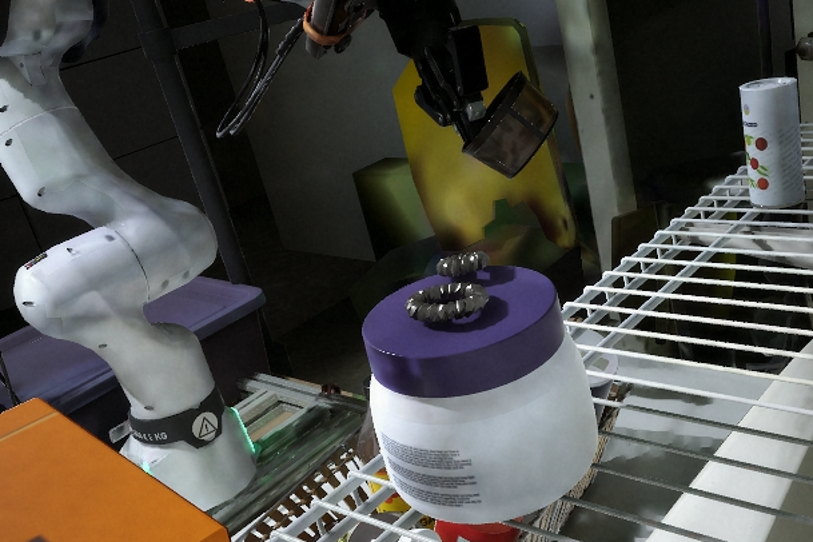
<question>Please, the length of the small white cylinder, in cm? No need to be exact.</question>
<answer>approximately 10 centimeters</answer>
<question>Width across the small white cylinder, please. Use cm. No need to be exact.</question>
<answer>approximately 4 centimeters</answer>
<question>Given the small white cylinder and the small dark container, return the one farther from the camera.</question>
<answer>the small dark container</answer>
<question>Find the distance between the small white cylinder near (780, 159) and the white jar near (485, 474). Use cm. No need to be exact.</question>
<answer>approximately 39 centimeters</answer>
